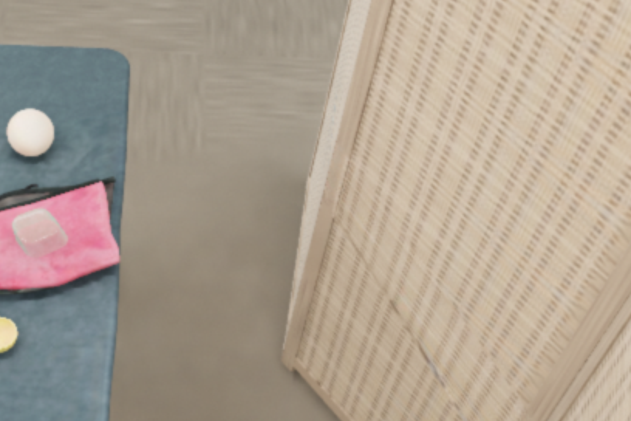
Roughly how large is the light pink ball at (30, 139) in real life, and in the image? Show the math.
True span ≈ 6.3 cm
Opposite edges: (30, 108), (30, 156)
Span in pixels = 156 - 108 = 48 px
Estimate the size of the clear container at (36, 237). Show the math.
True span ≈ 5.8 cm
Opposite edges: (28, 212), (49, 253)
Span in pixels = √((49 - 28)² + (253 - 212)²) = 46 px
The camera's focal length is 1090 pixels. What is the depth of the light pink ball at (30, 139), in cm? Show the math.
Depth = focal length × true span / span in pixels = 1090 × 6.3 / 48 = 143.1 cm
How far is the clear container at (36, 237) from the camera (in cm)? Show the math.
Depth = focal length × true span / span in pixels = 1090 × 5.8 / 46 = 137.4 cm
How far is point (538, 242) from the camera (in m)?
1.406
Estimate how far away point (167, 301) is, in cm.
227.6
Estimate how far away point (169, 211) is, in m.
2.423
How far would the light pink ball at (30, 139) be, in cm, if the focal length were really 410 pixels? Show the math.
Depth = focal length × true span / span in pixels = 410 × 6.3 / 48 = 53.8 cm
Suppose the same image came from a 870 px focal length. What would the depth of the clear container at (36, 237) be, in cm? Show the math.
Depth = focal length × true span / span in pixels = 870 × 5.8 / 46 = 109.7 cm
